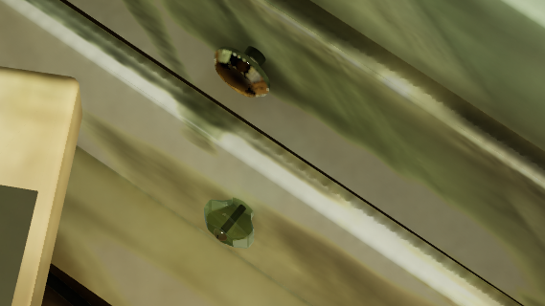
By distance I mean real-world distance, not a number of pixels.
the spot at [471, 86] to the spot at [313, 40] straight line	0.1 meters.
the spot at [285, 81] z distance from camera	1.3 meters.
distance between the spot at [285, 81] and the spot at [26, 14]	0.2 meters.
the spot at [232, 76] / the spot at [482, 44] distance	0.2 meters.
